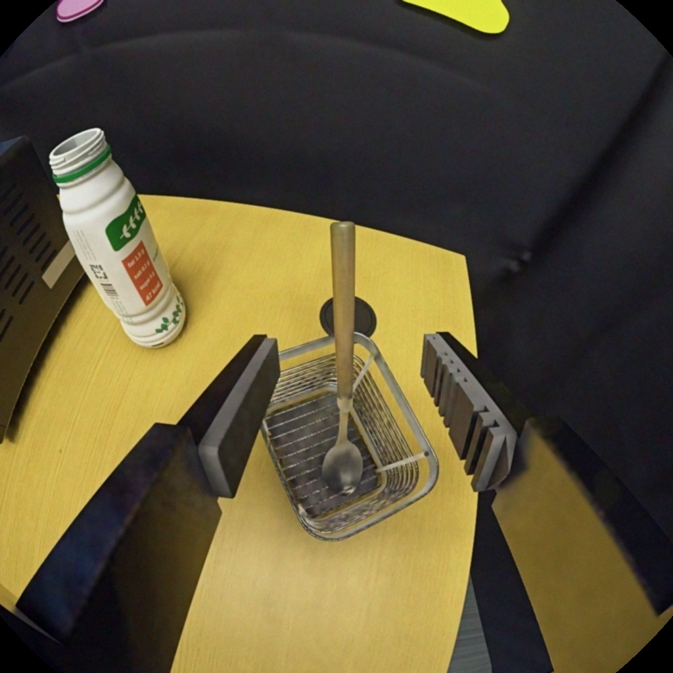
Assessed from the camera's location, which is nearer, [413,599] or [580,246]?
[413,599]

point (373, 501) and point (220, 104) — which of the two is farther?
point (220, 104)

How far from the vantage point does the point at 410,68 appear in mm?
295

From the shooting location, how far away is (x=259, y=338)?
0.075 metres

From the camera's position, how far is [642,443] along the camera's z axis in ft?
1.040

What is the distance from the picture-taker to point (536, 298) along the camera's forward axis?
0.663 meters

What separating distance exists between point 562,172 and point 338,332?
22.63 inches

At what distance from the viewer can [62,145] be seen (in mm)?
99

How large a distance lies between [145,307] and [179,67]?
407 millimetres

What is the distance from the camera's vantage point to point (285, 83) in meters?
0.329

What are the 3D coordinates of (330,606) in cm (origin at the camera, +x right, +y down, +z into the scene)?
(-0.5, 20.9, 16.7)

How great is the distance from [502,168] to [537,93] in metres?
0.164

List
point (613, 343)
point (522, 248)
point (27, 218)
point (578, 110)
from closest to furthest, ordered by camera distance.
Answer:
point (27, 218) → point (578, 110) → point (613, 343) → point (522, 248)

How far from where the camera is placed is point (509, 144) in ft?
1.251

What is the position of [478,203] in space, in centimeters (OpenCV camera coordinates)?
(28.3, -26.5, 51.4)

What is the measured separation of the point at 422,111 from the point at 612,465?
0.727m

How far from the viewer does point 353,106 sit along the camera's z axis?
36.4 centimetres
